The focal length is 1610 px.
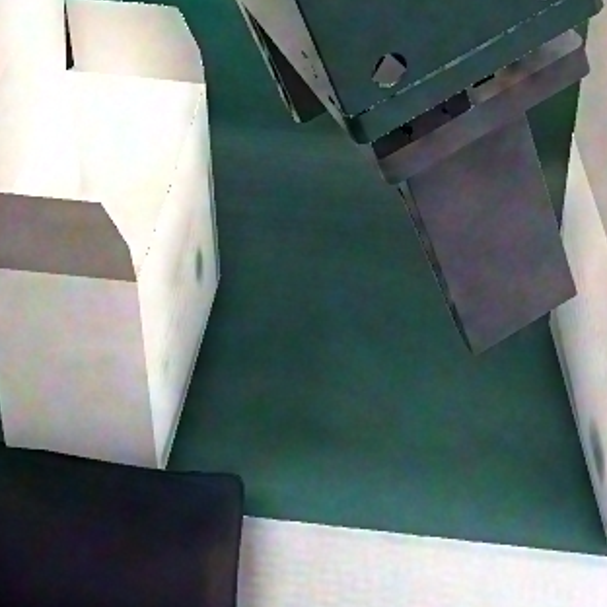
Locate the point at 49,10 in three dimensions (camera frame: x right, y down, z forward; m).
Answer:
(-0.082, -0.094, 0.523)

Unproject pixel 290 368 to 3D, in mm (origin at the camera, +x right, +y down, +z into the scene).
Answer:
(-4, 23, 584)

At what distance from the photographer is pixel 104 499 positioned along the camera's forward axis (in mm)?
528

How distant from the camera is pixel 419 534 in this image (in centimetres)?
53.1

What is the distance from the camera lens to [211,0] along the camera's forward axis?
2.480ft

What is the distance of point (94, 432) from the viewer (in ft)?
1.743

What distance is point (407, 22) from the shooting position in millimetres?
224

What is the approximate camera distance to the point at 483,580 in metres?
0.512

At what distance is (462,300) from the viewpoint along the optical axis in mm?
301

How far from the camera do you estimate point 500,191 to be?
0.940 feet

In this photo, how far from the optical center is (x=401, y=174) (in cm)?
24.7

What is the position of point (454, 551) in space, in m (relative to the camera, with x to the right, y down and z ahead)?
(0.048, 0.079, 0.520)
